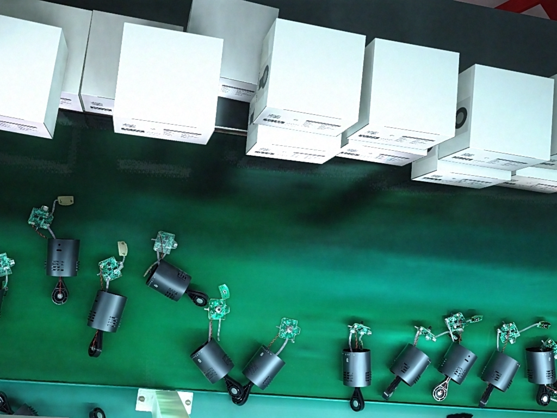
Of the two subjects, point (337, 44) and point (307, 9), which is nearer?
point (337, 44)

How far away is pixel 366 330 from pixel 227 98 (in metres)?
0.527

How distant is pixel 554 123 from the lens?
3.866 feet

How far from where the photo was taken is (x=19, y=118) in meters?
0.968

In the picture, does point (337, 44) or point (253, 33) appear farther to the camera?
point (253, 33)

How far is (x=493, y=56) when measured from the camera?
1.425 metres

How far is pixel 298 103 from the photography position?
1.064 m

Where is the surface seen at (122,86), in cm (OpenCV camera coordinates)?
(-24.0, -18.8, 100.5)

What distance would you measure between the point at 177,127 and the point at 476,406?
2.732 ft

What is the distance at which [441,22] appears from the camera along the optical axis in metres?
1.406

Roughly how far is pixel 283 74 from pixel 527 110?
444 millimetres

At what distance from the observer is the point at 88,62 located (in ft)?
3.659

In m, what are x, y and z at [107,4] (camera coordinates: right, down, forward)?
(-0.327, -0.391, 1.252)

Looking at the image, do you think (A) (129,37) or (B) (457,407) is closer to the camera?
(A) (129,37)

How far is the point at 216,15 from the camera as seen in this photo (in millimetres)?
1174

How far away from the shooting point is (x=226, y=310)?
4.081 feet

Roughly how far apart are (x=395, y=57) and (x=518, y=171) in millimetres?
363
